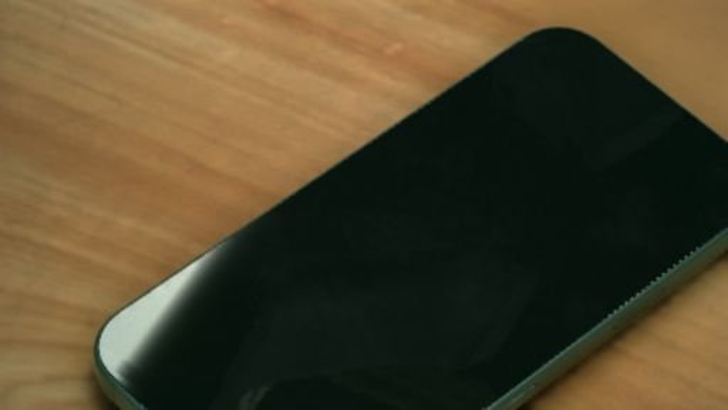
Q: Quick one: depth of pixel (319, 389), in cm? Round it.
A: 57 cm.
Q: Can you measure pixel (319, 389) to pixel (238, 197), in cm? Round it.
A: 6 cm.
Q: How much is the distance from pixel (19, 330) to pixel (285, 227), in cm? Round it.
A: 6 cm.
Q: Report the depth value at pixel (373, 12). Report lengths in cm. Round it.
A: 65 cm.
